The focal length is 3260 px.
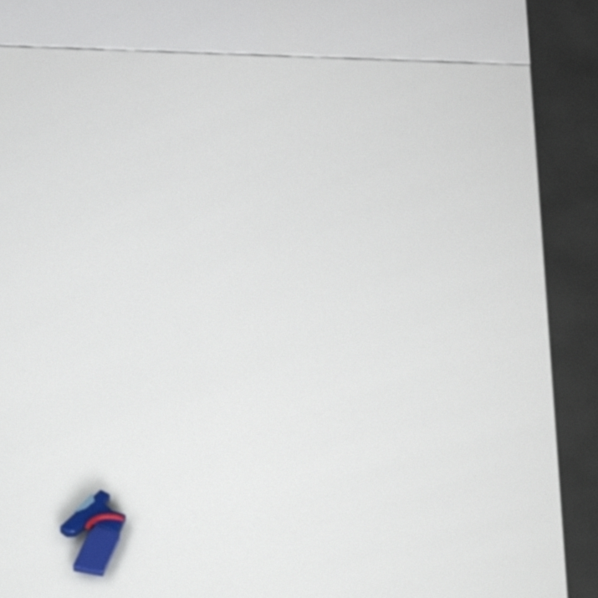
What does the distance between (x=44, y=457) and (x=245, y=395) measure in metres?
0.118

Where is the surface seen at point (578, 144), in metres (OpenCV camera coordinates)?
(0.245, -0.136, 2.860)

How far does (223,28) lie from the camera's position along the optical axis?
197.0 cm

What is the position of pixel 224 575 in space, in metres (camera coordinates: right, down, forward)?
(-0.040, 0.147, 1.730)

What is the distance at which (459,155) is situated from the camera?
191.6cm

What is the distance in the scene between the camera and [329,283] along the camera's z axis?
6.082 ft

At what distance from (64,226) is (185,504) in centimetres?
20.5

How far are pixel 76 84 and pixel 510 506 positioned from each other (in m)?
0.386

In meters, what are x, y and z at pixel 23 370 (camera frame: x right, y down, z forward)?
(-0.153, 0.039, 1.807)

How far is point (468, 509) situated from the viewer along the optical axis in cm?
176.2

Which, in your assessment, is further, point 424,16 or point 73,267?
point 424,16

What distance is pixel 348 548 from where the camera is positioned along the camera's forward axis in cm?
174.4

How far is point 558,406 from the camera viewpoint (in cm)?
268.4

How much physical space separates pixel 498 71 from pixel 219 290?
23.8 centimetres

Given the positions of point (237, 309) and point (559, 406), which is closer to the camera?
point (237, 309)

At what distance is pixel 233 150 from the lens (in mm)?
1911

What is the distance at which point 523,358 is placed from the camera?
1.826m

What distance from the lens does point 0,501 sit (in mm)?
1753

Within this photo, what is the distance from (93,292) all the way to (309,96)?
19.5 centimetres

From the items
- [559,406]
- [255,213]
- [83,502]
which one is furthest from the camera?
[559,406]

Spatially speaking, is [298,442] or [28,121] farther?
[28,121]

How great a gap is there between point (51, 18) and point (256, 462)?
34.6 centimetres

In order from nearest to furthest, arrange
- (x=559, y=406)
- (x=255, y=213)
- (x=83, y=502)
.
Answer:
(x=83, y=502) < (x=255, y=213) < (x=559, y=406)
